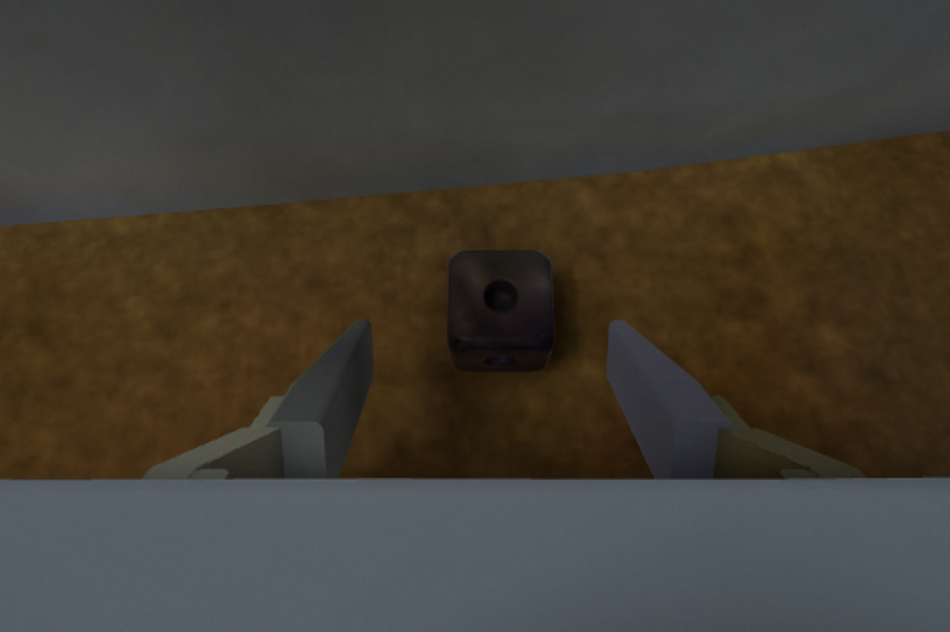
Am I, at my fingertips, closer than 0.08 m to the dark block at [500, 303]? yep
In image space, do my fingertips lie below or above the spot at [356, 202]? below
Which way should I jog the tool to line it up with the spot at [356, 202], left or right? left
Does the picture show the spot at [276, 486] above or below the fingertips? below
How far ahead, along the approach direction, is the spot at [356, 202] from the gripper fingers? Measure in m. roughly 0.092 m
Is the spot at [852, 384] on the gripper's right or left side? right
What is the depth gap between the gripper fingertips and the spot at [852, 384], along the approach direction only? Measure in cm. roughly 4.2 cm
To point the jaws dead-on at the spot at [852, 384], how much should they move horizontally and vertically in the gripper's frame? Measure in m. 0.135 m right and 0.030 m down
